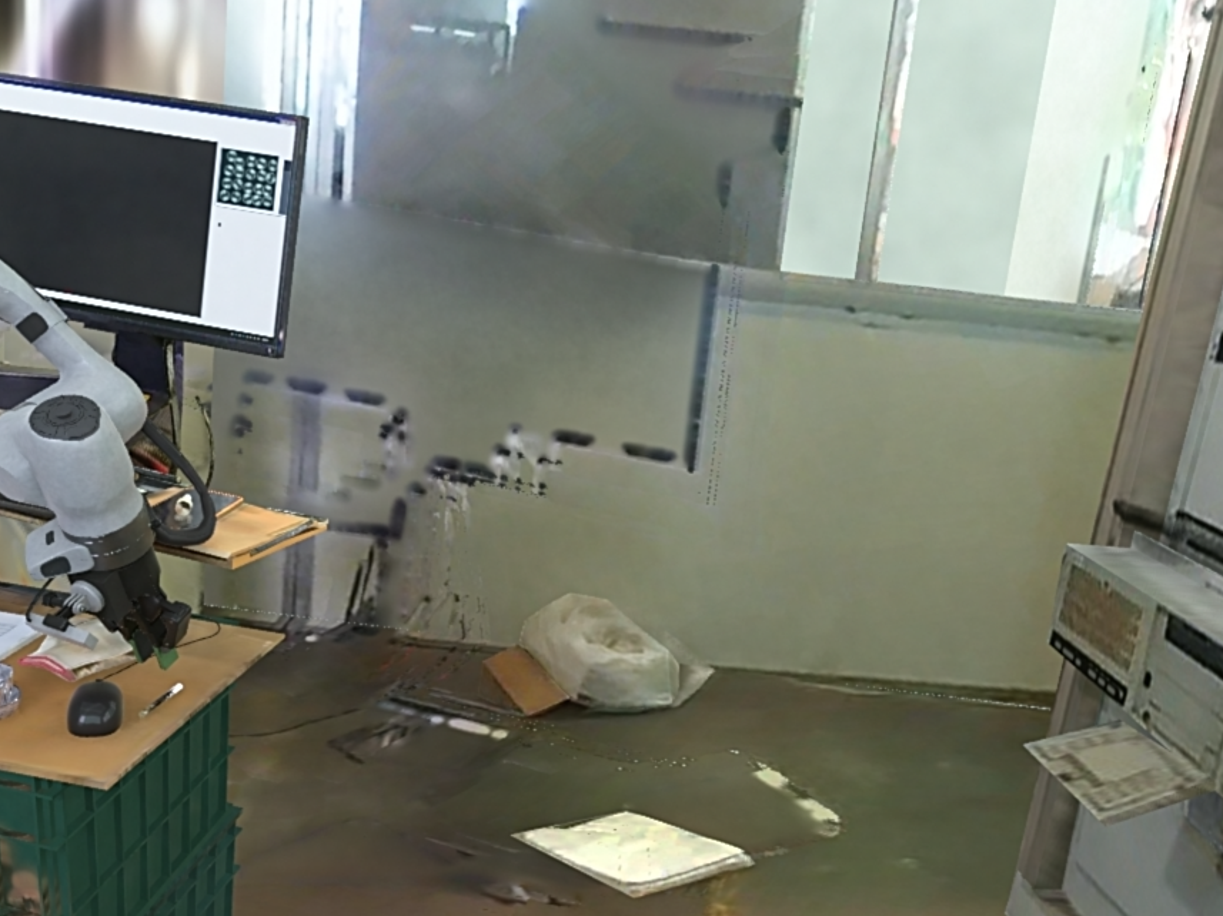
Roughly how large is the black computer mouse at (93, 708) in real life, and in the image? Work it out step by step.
Real span ≈ 5.9 cm
Opposite edges: (67, 708), (123, 708)
Span in pixels = 123 - 67 = 56 px
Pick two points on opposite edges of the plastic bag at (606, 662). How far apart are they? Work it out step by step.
Real span ≈ 36.0 cm
Opposite edges: (542, 609), (659, 706)
Span in pixels = √((659 - 542)² + (706 - 609)²) = 152 px
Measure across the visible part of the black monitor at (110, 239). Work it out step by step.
Real span ≈ 32.9 cm
Opposite edges: (98, 330), (132, 91)
Span in pixels = √((132 - 98)² + (330 - 91)²) = 241 px
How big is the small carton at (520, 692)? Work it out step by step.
Real span ≈ 18.0 cm
Opposite edges: (487, 659), (540, 712)
Span in pixels = √((540 - 487)² + (712 - 659)²) = 75 px
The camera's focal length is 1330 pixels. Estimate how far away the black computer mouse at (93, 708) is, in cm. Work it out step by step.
Distance = focal length · real span / span in pixels = 1330 · 5.9 / 56 = 140.1 cm
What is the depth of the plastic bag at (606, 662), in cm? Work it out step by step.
Distance = focal length · real span / span in pixels = 1330 · 36.0 / 152 = 315.0 cm
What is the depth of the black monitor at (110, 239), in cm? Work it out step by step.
Distance = focal length · real span / span in pixels = 1330 · 32.9 / 241 = 181.6 cm
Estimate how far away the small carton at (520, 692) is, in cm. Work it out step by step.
Distance = focal length · real span / span in pixels = 1330 · 18.0 / 75 = 319.2 cm
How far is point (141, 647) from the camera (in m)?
1.548
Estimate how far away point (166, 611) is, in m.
1.480
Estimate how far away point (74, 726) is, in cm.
146.5
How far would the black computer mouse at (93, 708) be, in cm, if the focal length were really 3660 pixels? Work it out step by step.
Distance = focal length · real span / span in pixels = 3660 · 5.9 / 56 = 385.6 cm
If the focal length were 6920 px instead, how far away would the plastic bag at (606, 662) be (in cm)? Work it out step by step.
Distance = focal length · real span / span in pixels = 6920 · 36.0 / 152 = 1638.9 cm
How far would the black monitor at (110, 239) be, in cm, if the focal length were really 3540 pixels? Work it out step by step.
Distance = focal length · real span / span in pixels = 3540 · 32.9 / 241 = 483.3 cm
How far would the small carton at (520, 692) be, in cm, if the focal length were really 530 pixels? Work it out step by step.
Distance = focal length · real span / span in pixels = 530 · 18.0 / 75 = 127.2 cm
